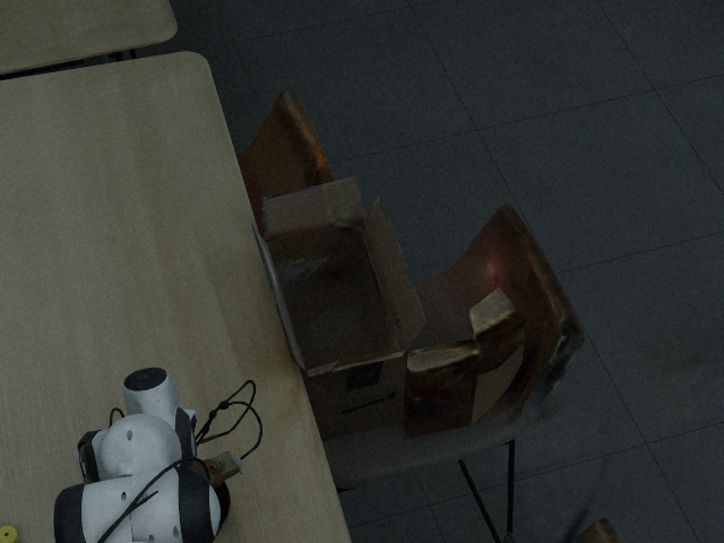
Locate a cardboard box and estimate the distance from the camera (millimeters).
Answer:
[335, 275], 3297 millimeters

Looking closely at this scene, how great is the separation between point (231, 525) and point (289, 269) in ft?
2.238

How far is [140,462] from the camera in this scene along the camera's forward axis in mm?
2069

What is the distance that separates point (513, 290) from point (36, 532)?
3.605ft

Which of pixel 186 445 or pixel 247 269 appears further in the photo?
pixel 247 269

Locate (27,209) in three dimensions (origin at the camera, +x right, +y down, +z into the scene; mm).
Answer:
(-683, -126, 3186)

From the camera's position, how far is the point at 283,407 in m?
2.889

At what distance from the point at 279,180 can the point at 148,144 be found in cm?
32.8

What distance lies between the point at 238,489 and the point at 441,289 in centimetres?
80.7

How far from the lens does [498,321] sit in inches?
120.70

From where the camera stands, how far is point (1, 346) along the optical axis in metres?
2.961

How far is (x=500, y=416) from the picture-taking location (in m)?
3.182

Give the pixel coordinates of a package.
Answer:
[424, 407]

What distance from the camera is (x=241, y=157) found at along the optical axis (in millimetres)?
3608

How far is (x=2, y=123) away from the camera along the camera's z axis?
10.966 feet

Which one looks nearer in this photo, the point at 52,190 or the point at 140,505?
the point at 140,505

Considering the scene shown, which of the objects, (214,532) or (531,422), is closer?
(214,532)

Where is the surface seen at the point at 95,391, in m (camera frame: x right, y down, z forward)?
(-0.495, 0.224, 2.901)

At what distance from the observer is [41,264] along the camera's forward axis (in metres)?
3.094
